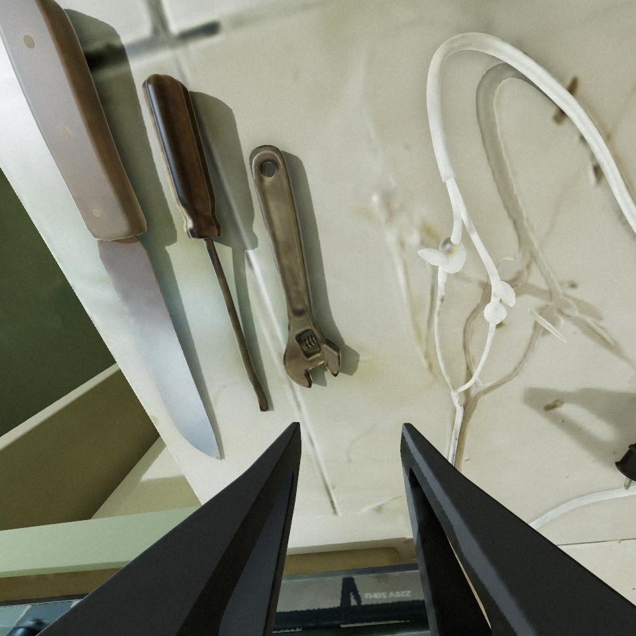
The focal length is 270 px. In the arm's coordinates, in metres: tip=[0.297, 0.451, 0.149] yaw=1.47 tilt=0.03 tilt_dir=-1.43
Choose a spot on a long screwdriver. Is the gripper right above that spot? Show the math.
Long screwdriver: pixel (166, 113)
Where the gripper would land: (354, 322)
Offset right in the picture: about -0.100 m
Offset up in the picture: about 0.127 m
Picture right, in the arm's axes = (cos(yaw), sin(yaw)) = (cos(1.47), sin(1.47)) = (0.101, 0.995)
Picture up, in the arm's axes = (-sin(yaw), cos(yaw)) = (-0.995, 0.101)
Move = offset right * picture right + offset up * picture up = -0.100 * (0.101, 0.995) + 0.127 * (-0.995, 0.101) = (-0.136, -0.087) m
Target = tip + move = (0.297, 0.451) + (-0.136, -0.087) = (0.161, 0.364) m
Distance to move = sqrt((-0.136)^2 + (-0.087)^2) = 0.161 m
Lined up (within 0.02 m)? 0.161 >= 0.02, so no
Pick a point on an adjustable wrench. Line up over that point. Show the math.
Adjustable wrench: pixel (269, 188)
Where the gripper would land: (354, 322)
Offset right in the picture: about -0.054 m
Offset up in the picture: about 0.092 m
Picture right, in the arm's axes = (cos(yaw), sin(yaw)) = (cos(1.47), sin(1.47)) = (0.101, 0.995)
Picture up, in the arm's axes = (-sin(yaw), cos(yaw)) = (-0.995, 0.101)
Move = offset right * picture right + offset up * picture up = -0.054 * (0.101, 0.995) + 0.092 * (-0.995, 0.101) = (-0.097, -0.044) m
Target = tip + move = (0.297, 0.451) + (-0.097, -0.044) = (0.200, 0.407) m
Distance to move = sqrt((-0.097)^2 + (-0.044)^2) = 0.107 m
Lined up before the move (within 0.02 m)? 0.107 >= 0.02, so no
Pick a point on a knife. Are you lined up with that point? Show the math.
Knife: pixel (76, 148)
Where the gripper would land: (354, 322)
Offset right in the picture: about -0.159 m
Offset up in the picture: about 0.113 m
Picture right, in the arm's axes = (cos(yaw), sin(yaw)) = (cos(1.47), sin(1.47)) = (0.101, 0.995)
Picture up, in the arm's axes = (-sin(yaw), cos(yaw)) = (-0.995, 0.101)
Move = offset right * picture right + offset up * picture up = -0.159 * (0.101, 0.995) + 0.113 * (-0.995, 0.101) = (-0.128, -0.147) m
Target = tip + move = (0.297, 0.451) + (-0.128, -0.147) = (0.169, 0.304) m
Distance to move = sqrt((-0.128)^2 + (-0.147)^2) = 0.195 m
Lined up (within 0.02 m)? 0.195 >= 0.02, so no
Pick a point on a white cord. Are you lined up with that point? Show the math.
White cord: pixel (488, 43)
Where the gripper would land: (354, 322)
Offset right in the picture: about 0.065 m
Offset up in the picture: about 0.156 m
Picture right, in the arm's axes = (cos(yaw), sin(yaw)) = (cos(1.47), sin(1.47)) = (0.101, 0.995)
Picture up, in the arm's axes = (-sin(yaw), cos(yaw)) = (-0.995, 0.101)
Move = offset right * picture right + offset up * picture up = 0.065 * (0.101, 0.995) + 0.156 * (-0.995, 0.101) = (-0.149, 0.080) m
Target = tip + move = (0.297, 0.451) + (-0.149, 0.080) = (0.148, 0.531) m
Distance to move = sqrt((-0.149)^2 + 0.080^2) = 0.169 m
Lined up (within 0.02 m)? 0.169 >= 0.02, so no
